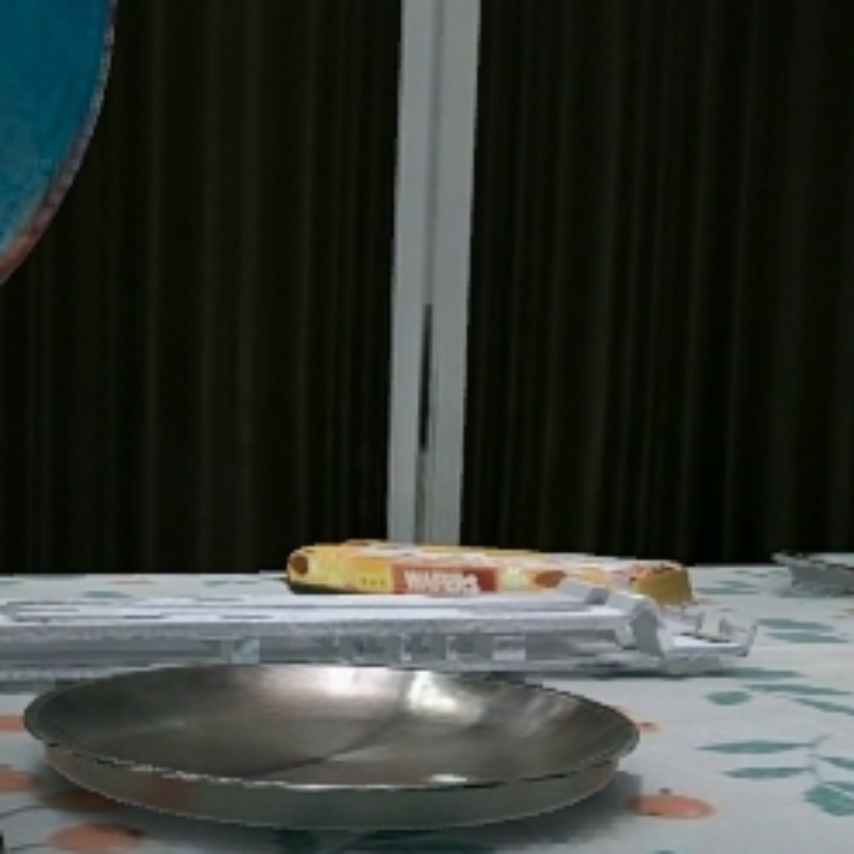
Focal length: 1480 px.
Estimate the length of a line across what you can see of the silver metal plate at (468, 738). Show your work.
Real size ≈ 13.0 cm
Edges: (41, 746), (635, 746)
Size in pixels = 635 − 41 = 594 px
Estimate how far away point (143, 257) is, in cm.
94.2
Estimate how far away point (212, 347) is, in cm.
95.4
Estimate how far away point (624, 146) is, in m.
1.068
